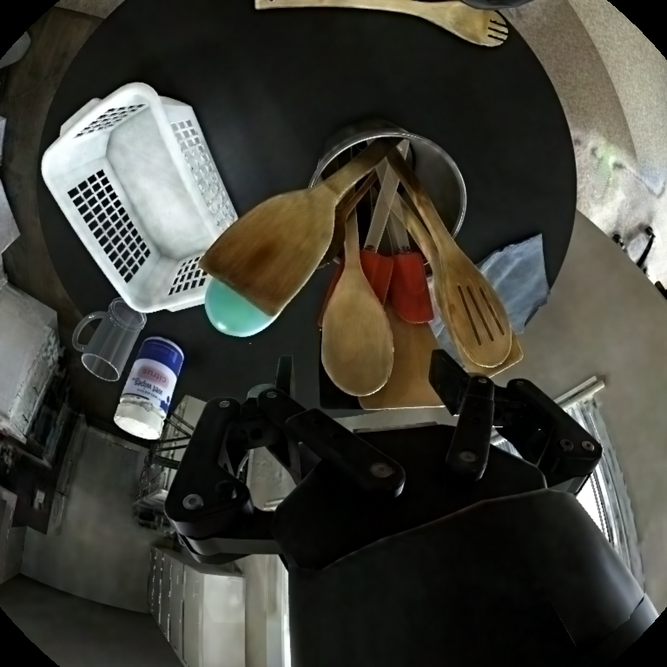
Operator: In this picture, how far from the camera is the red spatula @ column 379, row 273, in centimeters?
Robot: 26.2
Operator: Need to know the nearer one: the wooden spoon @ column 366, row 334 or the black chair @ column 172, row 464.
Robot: wooden spoon
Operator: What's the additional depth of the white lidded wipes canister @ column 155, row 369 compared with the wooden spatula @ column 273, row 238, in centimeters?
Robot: 36.5
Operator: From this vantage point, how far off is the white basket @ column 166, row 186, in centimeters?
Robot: 34.7
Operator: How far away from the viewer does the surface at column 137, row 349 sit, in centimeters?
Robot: 62.8
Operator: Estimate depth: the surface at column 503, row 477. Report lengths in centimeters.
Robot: 7.0
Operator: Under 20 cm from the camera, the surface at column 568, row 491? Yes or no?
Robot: yes
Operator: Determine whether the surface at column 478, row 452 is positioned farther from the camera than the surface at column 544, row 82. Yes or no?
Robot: no
